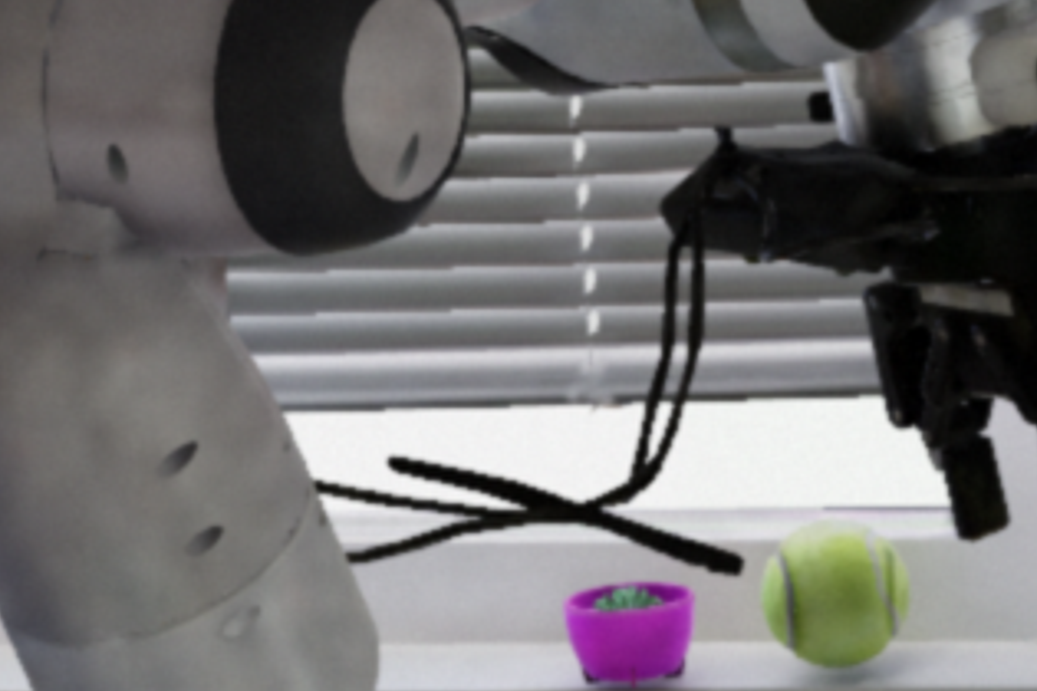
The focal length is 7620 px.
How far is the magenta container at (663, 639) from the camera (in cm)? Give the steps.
Actual size ≈ 5.2 cm
Edges: (569, 635), (691, 635)
Size in pixels = 691 - 569 = 122 px
Distance from the camera = focal length · actual size / size in pixels = 7620 · 5.2 / 122 = 324.8 cm
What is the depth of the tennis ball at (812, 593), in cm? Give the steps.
Actual size ≈ 6.3 cm
Edges: (760, 593), (908, 593)
Size in pixels = 908 - 760 = 148 px
Distance from the camera = focal length · actual size / size in pixels = 7620 · 6.3 / 148 = 324.4 cm
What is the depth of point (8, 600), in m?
2.445
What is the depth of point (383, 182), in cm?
240.8
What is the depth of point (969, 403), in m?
2.970
